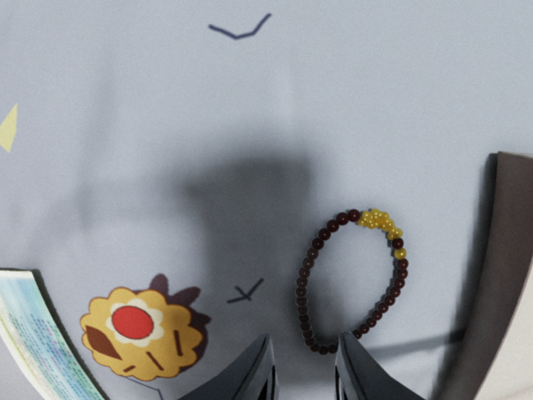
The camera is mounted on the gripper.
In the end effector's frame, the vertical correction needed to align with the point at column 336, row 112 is 8.0 centimeters up.
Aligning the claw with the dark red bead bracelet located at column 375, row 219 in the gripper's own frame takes 2.8 centimeters right and 3.9 centimeters up.
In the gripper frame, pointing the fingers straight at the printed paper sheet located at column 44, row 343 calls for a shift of 20.0 centimeters left and 5.8 centimeters down.
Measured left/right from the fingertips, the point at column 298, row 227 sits 0.3 centimeters left.
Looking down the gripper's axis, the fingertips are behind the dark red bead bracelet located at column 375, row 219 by 2.9 centimeters.
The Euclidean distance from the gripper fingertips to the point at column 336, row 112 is 9.0 centimeters.
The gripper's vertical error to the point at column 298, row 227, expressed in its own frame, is 3.3 centimeters up.
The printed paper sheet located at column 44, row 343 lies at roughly 12.0 centimeters from the camera.
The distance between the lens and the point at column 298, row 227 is 11.4 centimeters.
